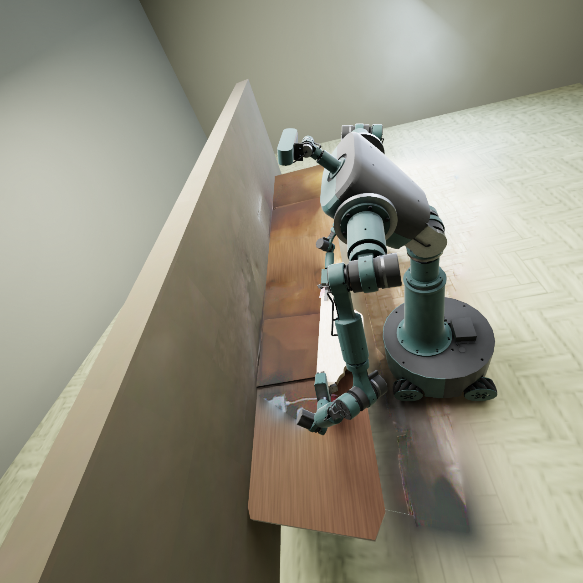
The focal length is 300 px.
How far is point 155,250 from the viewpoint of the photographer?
1.057 meters

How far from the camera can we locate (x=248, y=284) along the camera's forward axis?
1.602 m

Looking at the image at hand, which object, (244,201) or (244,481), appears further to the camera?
(244,201)

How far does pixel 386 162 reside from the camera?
89.4 centimetres

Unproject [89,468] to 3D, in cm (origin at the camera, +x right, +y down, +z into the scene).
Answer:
(-38.9, 34.1, 57.1)

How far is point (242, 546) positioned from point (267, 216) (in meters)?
1.949

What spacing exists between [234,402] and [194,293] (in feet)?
1.530

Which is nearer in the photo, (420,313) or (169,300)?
(169,300)

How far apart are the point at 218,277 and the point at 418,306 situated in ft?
2.766

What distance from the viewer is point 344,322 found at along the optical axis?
27.76 inches

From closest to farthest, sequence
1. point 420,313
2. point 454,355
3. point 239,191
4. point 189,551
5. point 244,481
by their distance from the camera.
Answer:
1. point 189,551
2. point 244,481
3. point 420,313
4. point 454,355
5. point 239,191

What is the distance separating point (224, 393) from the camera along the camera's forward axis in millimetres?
1119

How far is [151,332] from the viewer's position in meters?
0.812

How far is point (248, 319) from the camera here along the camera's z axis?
59.08 inches

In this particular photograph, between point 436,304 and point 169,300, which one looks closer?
point 169,300

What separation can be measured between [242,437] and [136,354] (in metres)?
0.642

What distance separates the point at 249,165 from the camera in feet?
6.962

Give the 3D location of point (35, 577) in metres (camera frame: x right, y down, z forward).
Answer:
(-0.400, 0.447, 0.465)

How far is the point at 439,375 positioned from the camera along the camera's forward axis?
131.8 cm

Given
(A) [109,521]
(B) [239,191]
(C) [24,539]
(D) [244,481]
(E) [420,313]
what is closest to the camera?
(C) [24,539]

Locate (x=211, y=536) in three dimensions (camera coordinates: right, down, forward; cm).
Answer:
(-23.6, 72.4, 87.7)

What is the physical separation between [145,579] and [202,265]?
2.921 ft

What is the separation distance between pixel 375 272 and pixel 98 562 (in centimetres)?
76.9
